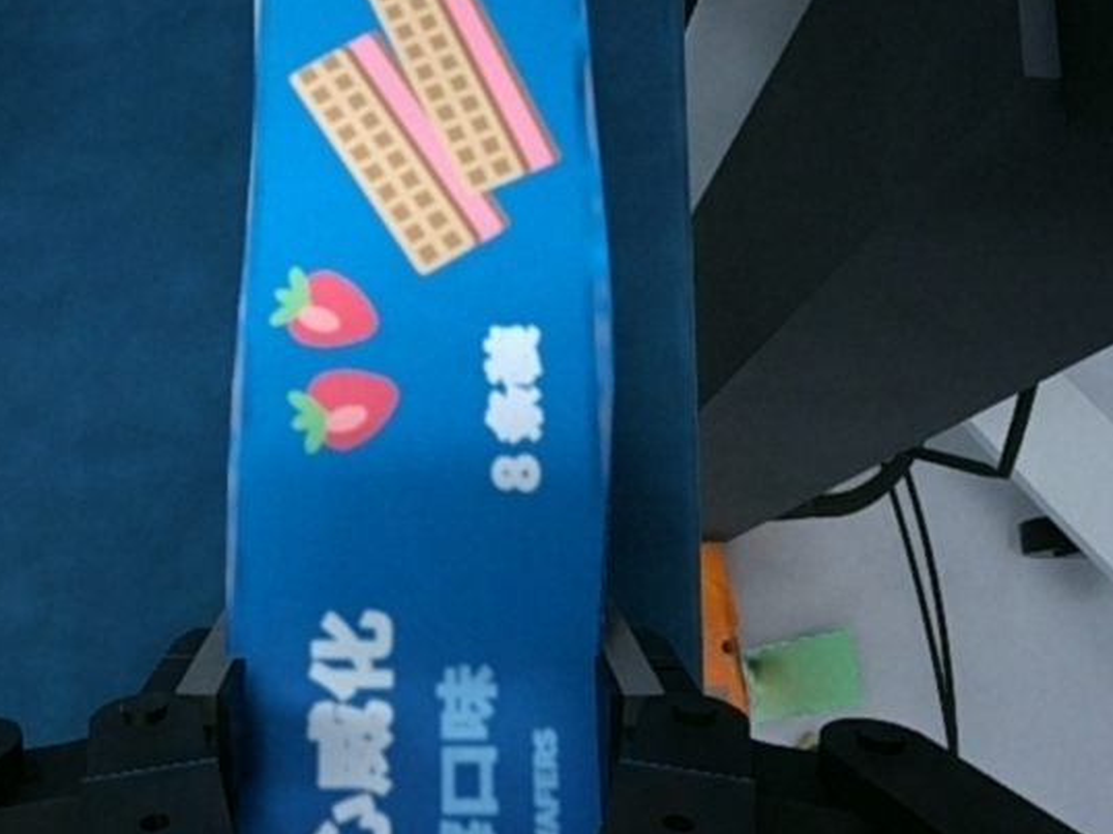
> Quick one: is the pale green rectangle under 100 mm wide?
yes
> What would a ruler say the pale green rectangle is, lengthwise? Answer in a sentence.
At full length, the pale green rectangle measures close to 103 mm.
